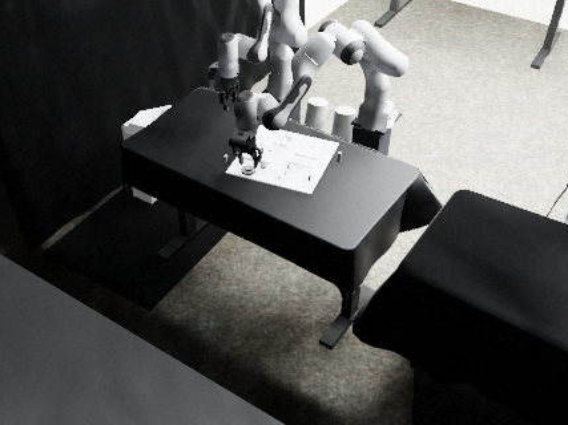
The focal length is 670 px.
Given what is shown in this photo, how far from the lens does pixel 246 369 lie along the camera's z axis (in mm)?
2975

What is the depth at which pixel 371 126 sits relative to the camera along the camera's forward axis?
3.07 meters

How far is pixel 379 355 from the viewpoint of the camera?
9.994 feet

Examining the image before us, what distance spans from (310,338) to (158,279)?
2.751 ft

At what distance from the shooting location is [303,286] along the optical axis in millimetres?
3358

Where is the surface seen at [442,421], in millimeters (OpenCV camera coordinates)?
(661, 875, 2792)

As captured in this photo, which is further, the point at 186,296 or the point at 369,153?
the point at 186,296

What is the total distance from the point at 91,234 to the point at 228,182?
1187 millimetres

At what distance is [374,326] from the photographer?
2.61 m

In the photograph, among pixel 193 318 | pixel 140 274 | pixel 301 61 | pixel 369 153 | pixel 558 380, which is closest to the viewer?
pixel 558 380

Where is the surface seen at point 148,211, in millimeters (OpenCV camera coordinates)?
(-768, -4, 3761)

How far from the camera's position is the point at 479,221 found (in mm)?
2685

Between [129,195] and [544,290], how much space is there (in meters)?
2.37

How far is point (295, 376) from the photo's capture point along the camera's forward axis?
9.687 feet

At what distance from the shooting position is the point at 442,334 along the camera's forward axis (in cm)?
245.6

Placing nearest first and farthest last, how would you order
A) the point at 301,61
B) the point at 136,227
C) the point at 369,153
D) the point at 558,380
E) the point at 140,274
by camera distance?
the point at 558,380
the point at 301,61
the point at 369,153
the point at 140,274
the point at 136,227

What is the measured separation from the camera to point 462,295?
7.847 feet

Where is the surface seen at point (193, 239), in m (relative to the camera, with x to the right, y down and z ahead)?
(-0.489, 0.147, 3.595)

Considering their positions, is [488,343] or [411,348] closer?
[488,343]

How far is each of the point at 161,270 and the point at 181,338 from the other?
1.497ft

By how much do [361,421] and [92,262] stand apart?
160.2 centimetres

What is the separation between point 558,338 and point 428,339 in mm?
458
